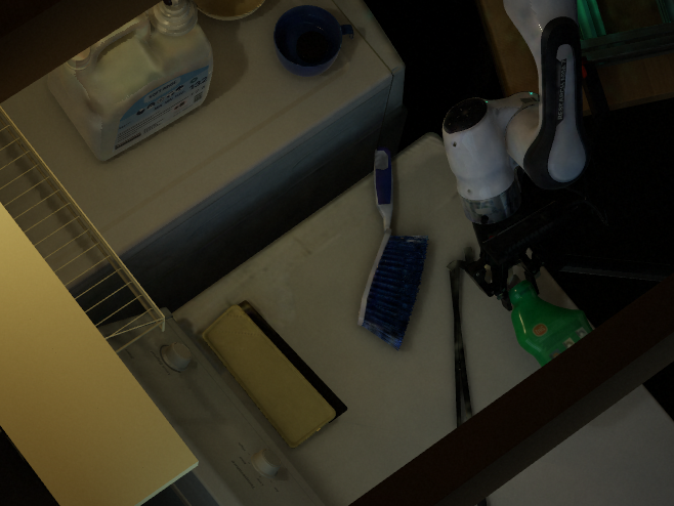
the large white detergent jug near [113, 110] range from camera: 412 cm
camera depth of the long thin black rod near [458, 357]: 428 cm
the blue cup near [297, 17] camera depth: 436 cm
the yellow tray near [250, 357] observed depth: 425 cm
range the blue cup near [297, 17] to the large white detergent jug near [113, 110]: 39 cm
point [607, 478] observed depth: 423 cm
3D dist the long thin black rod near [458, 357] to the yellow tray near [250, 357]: 32 cm
